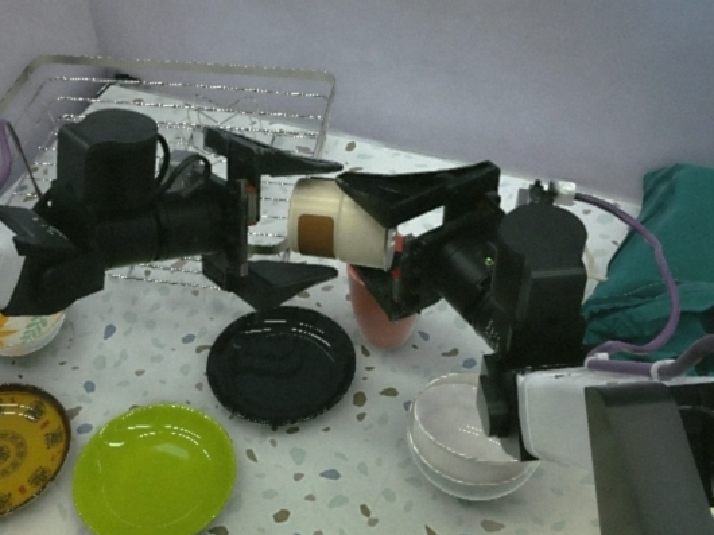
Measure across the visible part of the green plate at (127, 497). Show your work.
Actual size ≈ 15.1 cm
Edge pixels: (74, 470), (235, 470)
Apparent size = 235 - 74 = 161 px
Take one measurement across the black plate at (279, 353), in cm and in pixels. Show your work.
Actual size ≈ 15.2 cm
Edge pixels: (207, 380), (355, 351)
Apparent size = √((355 - 207)² + (380 - 351)²) = 151 px
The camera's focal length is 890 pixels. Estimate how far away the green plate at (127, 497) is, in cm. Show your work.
Distance = focal length × actual size / apparent size = 890 × 15.1 / 161 = 83.5 cm
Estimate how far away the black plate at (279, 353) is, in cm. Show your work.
Distance = focal length × actual size / apparent size = 890 × 15.2 / 151 = 89.6 cm
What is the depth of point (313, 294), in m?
0.982
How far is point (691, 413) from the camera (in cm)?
37.1
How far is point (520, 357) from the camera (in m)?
0.614
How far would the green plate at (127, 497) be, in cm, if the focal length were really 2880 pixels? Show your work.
Distance = focal length × actual size / apparent size = 2880 × 15.1 / 161 = 270.1 cm
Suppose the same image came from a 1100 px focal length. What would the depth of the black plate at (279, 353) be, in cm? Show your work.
Distance = focal length × actual size / apparent size = 1100 × 15.2 / 151 = 110.7 cm
